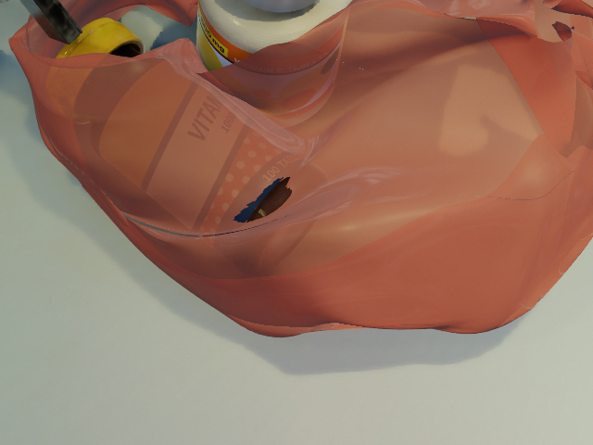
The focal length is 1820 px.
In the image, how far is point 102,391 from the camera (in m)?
0.677

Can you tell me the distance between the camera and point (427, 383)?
26.51 inches

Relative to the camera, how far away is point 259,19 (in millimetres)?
637

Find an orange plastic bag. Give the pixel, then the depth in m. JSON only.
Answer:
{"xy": [282, 275], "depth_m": 0.628}

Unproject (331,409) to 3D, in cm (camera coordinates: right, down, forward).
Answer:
(1.3, 6.9, 67.1)

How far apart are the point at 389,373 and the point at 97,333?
110mm

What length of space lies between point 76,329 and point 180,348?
4.0 cm

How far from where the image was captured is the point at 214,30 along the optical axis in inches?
25.52

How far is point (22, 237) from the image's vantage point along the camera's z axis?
0.698m

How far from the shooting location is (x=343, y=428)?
2.194ft

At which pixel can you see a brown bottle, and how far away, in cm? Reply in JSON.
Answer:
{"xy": [268, 202], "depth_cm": 64.3}

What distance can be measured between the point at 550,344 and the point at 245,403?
0.116 meters

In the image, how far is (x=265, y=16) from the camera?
63.7 centimetres

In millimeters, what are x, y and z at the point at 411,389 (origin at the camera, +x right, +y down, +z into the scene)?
(43, 62, 673)

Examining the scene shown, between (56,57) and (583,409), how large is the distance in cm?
23.3

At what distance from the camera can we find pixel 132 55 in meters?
0.678
